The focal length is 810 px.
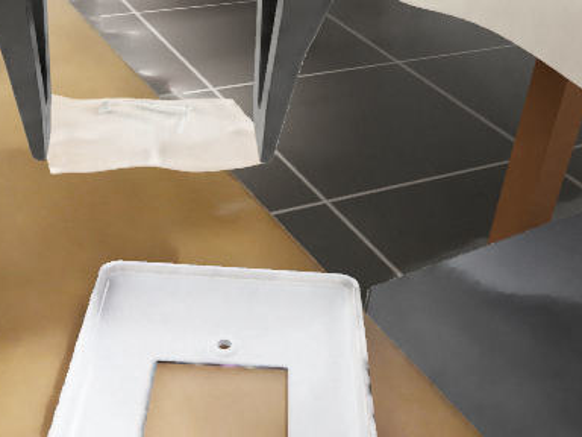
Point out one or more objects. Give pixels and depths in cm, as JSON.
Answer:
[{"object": "white faceplate", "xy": [138, 299], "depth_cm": 24.1}]

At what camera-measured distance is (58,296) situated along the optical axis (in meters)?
0.24

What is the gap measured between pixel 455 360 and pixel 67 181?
32.6cm

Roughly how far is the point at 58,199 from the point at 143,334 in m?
0.08

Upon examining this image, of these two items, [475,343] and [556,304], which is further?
[556,304]

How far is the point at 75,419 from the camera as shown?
0.20 m

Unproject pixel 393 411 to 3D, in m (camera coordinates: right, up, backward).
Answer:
(0.027, -0.051, -0.216)

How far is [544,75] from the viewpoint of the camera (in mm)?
761

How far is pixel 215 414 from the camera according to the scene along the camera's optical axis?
0.21 meters

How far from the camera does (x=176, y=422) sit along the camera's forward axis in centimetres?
20.7

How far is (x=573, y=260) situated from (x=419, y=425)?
46.9 cm

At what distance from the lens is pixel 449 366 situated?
0.53m

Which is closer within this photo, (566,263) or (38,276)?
(38,276)

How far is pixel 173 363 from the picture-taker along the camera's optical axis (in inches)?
8.78

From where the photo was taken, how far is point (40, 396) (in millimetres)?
210

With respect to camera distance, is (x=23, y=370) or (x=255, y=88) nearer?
(x=23, y=370)

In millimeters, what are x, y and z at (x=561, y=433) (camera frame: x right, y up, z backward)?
(164, -130, -492)

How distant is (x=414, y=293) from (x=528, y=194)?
281mm
